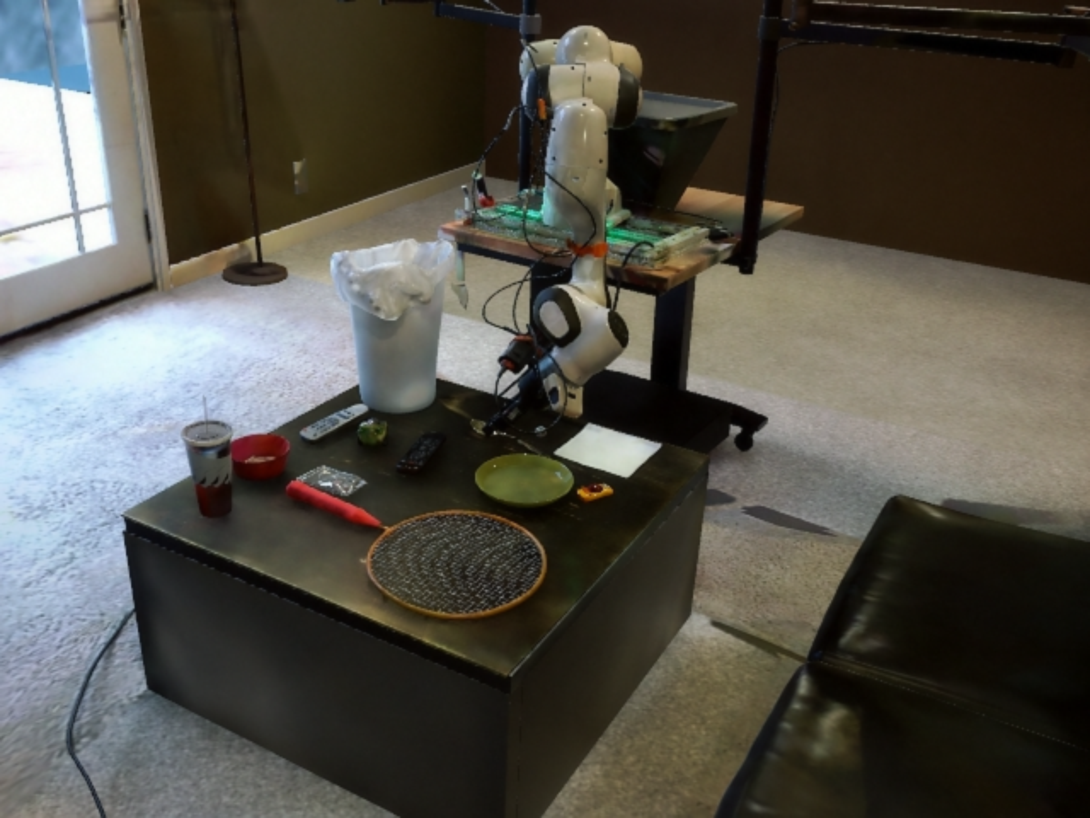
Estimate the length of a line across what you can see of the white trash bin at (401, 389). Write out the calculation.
True size ≈ 17.4 cm
Edges: (356, 353), (439, 343)
Apparent size = √((439 − 356)² + (353 − 343)²) = 84 px
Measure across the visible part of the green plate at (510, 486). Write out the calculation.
True size ≈ 18.5 cm
Edges: (475, 480), (573, 480)
Apparent size = 573 − 475 = 98 px
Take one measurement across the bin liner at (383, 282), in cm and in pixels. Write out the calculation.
True size ≈ 23.8 cm
Edges: (337, 291), (452, 269)
Apparent size = √((452 − 337)² + (291 − 269)²) = 117 px
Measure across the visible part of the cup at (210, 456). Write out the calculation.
True size ≈ 7.1 cm
Edges: (187, 456), (231, 456)
Apparent size = 231 − 187 = 44 px
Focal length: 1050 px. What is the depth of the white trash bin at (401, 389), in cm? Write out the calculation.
Depth = focal length × true size / apparent size = 1050 × 17.4 / 84 = 217.5 cm
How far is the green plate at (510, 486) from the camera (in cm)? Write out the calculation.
Depth = focal length × true size / apparent size = 1050 × 18.5 / 98 = 198.2 cm
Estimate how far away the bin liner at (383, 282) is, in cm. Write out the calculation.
Depth = focal length × true size / apparent size = 1050 × 23.8 / 117 = 213.6 cm
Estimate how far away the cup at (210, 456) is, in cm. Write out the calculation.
Depth = focal length × true size / apparent size = 1050 × 7.1 / 44 = 169.4 cm
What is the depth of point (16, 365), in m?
3.295
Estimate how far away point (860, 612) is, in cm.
169.6
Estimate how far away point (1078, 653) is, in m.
1.602
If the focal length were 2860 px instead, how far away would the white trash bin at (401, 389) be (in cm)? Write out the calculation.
Depth = focal length × true size / apparent size = 2860 × 17.4 / 84 = 592.4 cm
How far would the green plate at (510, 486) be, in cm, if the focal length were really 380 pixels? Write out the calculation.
Depth = focal length × true size / apparent size = 380 × 18.5 / 98 = 71.7 cm
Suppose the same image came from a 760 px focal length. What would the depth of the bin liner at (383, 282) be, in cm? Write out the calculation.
Depth = focal length × true size / apparent size = 760 × 23.8 / 117 = 154.6 cm
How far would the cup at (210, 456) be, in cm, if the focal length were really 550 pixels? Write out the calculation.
Depth = focal length × true size / apparent size = 550 × 7.1 / 44 = 88.8 cm
